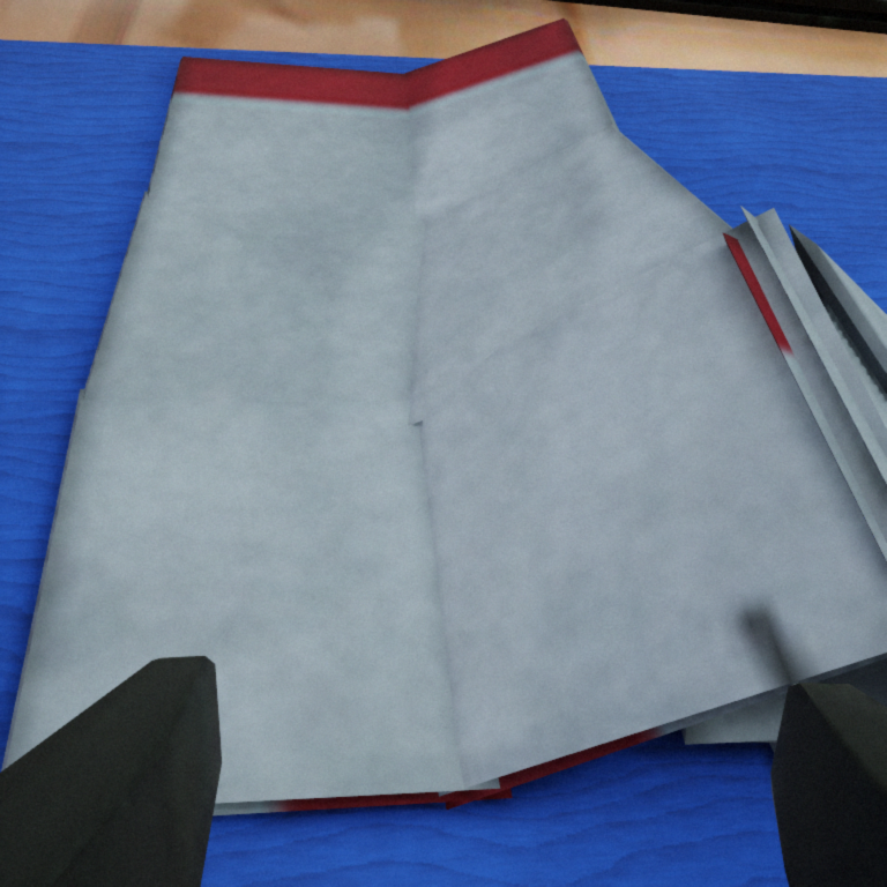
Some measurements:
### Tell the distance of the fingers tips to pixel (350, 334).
6in

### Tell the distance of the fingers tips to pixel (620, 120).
11in

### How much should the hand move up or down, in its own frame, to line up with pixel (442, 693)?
2in down

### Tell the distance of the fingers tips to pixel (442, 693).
4in

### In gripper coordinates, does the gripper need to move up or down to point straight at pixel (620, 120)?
up

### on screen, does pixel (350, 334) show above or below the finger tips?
above

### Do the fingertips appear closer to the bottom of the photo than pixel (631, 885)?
no

